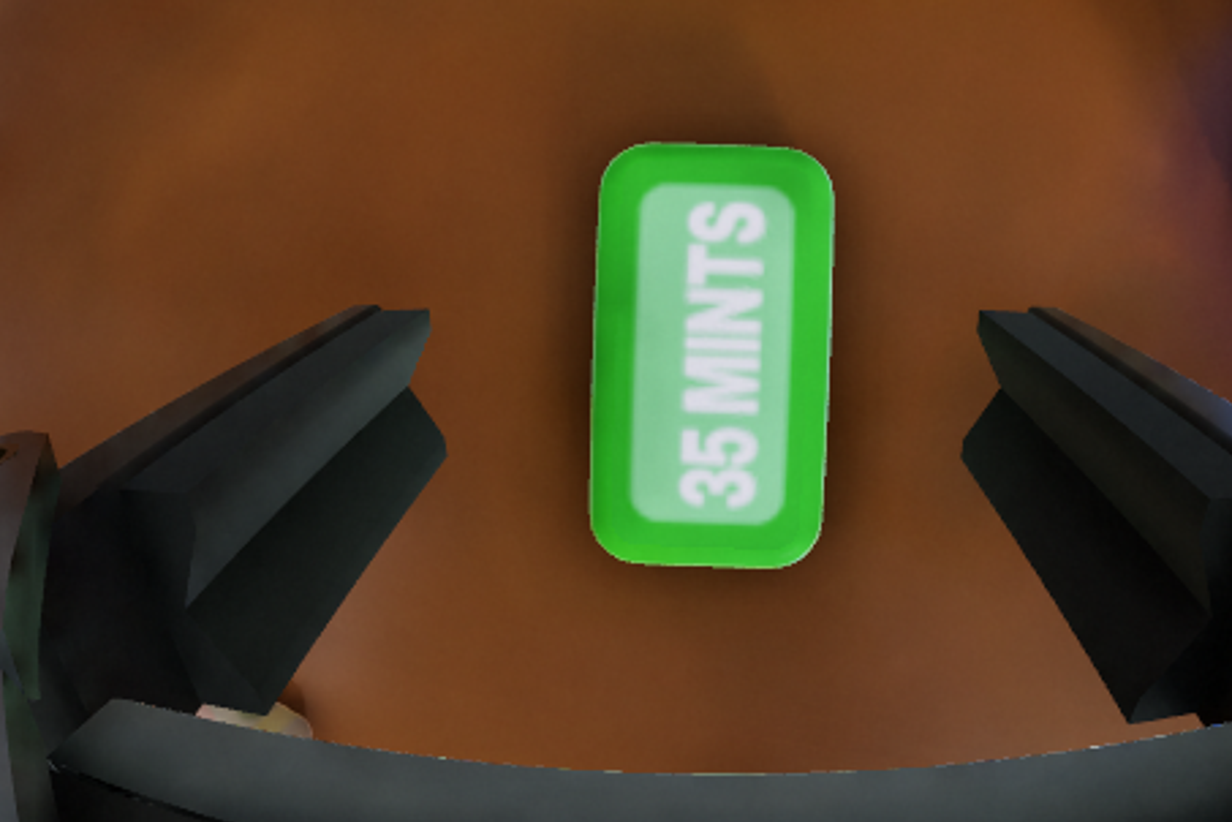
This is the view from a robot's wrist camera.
- From where this photo was taken, how far away is the small green block located at column 683, row 276 (cm)?
- Depth: 13.4 cm.
- From this photo, how wide is the small green block located at column 683, row 276 (cm)?
- The small green block located at column 683, row 276: about 4.3 cm.
- Along its longest axis, how long is the small green block located at column 683, row 276 (cm)?
- I'd say 7.9 cm.
